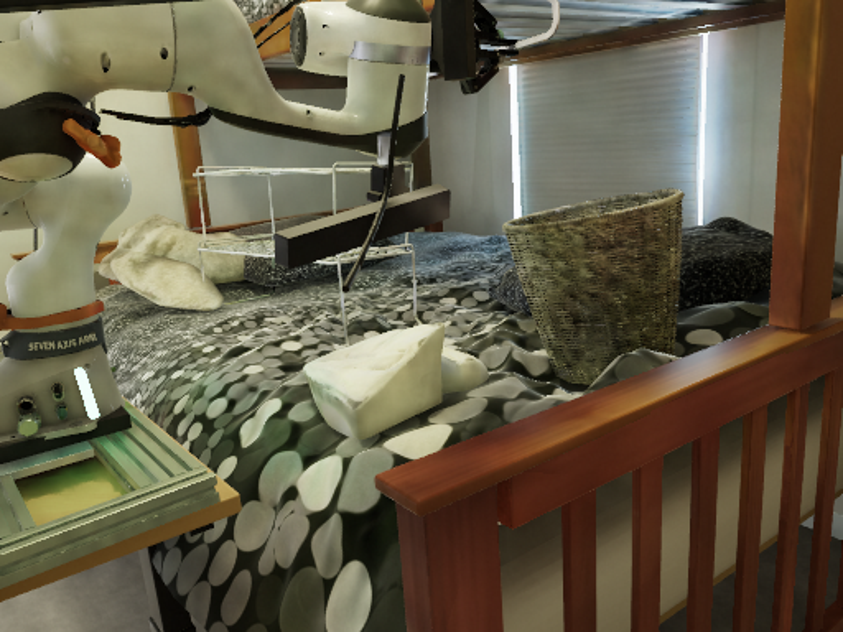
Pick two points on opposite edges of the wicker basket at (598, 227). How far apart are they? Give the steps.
Real size ≈ 23.5 cm
Edge pixels: (530, 307), (681, 269)
Size in the image = √((681 − 530)² + (307 − 269)²) = 156 px
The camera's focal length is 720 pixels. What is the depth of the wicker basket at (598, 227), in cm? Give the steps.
Distance = focal length × real size / size in the image = 720 × 23.5 / 156 = 108.5 cm
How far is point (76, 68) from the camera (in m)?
0.652
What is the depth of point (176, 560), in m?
1.077
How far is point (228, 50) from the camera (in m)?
0.699
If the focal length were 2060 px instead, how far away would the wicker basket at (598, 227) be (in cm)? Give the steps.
Distance = focal length × real size / size in the image = 2060 × 23.5 / 156 = 310.3 cm
